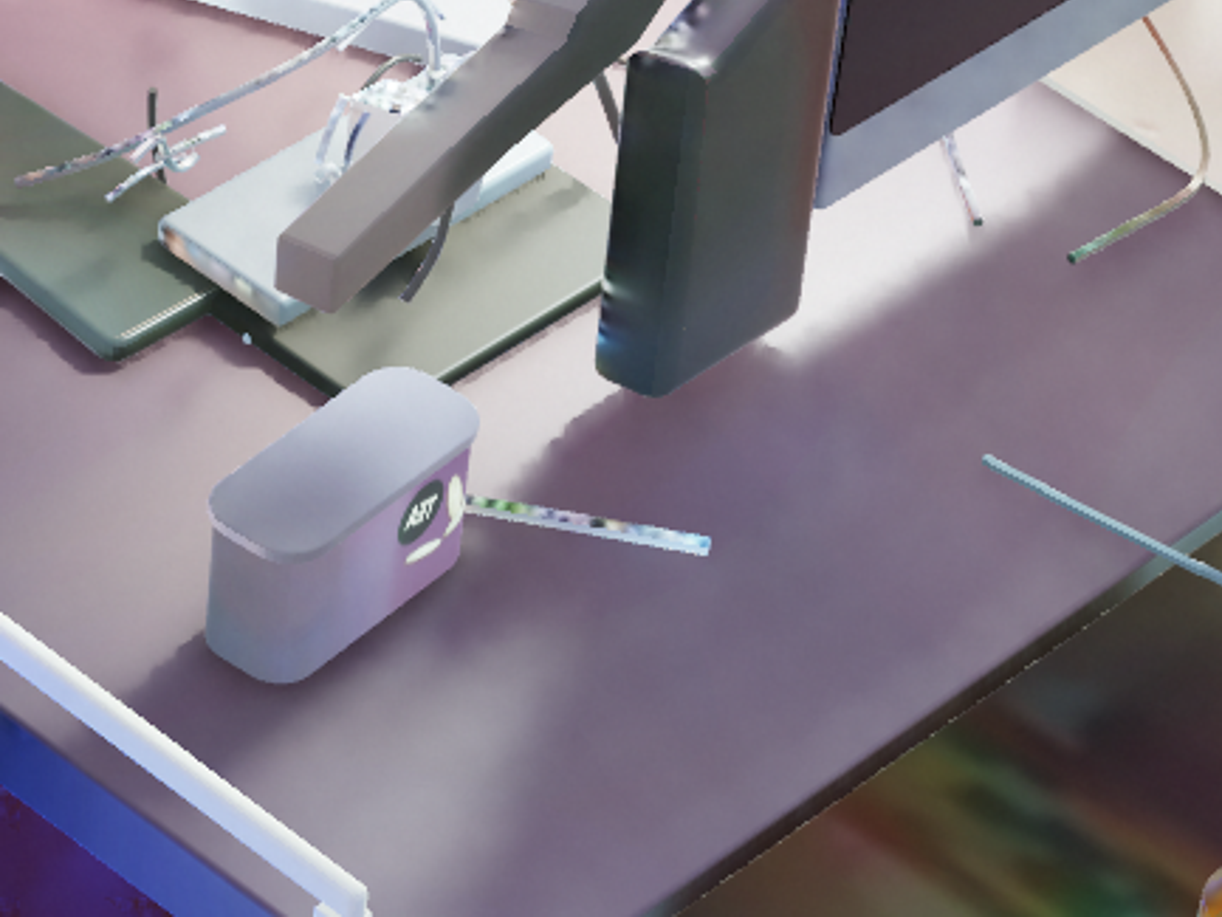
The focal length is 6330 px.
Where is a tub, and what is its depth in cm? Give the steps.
Pixel: (393, 478)
Edges: (206, 622), (479, 417)
Apparent span = √((479 − 206)² + (622 − 417)²) = 341 px
True span ≈ 16.4 cm
Depth = focal length × true span / apparent span = 6330 × 16.4 / 341 = 304.4 cm
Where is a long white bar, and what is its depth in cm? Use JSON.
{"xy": [323, 873], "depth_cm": 273.4}
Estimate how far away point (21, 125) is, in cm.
331.0
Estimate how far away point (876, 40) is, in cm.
317.8
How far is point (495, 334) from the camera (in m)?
3.229
